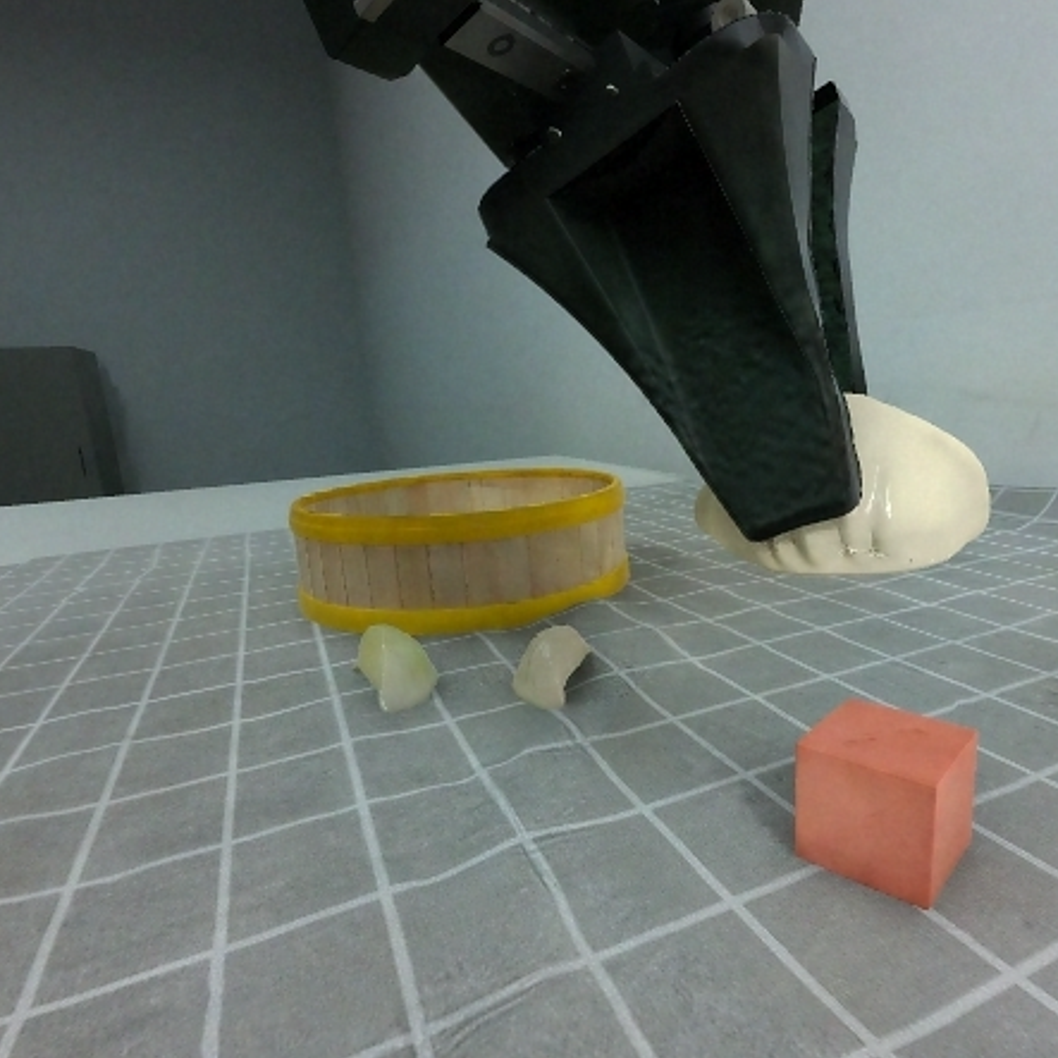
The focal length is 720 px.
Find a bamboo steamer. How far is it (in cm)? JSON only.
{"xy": [471, 545], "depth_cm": 38.7}
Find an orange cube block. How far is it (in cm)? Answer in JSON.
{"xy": [865, 796], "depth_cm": 17.6}
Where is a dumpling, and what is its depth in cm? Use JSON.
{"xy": [536, 677], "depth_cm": 30.0}
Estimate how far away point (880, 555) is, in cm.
12.7
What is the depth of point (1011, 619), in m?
0.37
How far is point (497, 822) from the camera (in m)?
0.21
